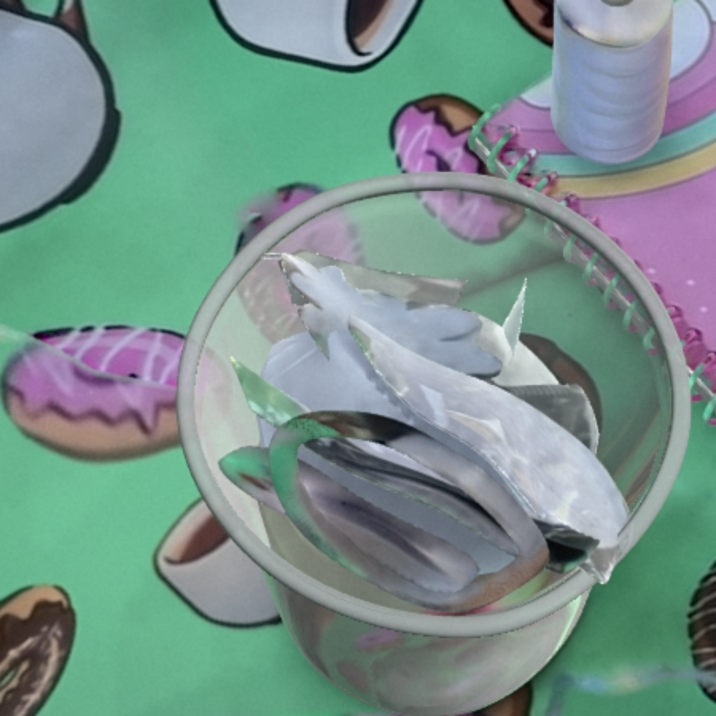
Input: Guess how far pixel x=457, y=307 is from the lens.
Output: Pixel x=457, y=307 appears at a camera distance of 73 cm.
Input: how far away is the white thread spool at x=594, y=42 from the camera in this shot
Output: From the lens, the white thread spool at x=594, y=42 is about 78 cm away.
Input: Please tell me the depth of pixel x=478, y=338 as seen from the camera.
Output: Along the camera's viewing axis, pixel x=478, y=338 is 74 cm out.
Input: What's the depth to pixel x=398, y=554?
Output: Along the camera's viewing axis, pixel x=398, y=554 is 67 cm out.
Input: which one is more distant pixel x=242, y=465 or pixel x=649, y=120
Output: Of the two, pixel x=242, y=465 and pixel x=649, y=120, the farther is pixel x=649, y=120.
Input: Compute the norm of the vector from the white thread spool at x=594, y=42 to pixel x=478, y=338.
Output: The actual distance between the white thread spool at x=594, y=42 and pixel x=478, y=338 is close to 9 cm.
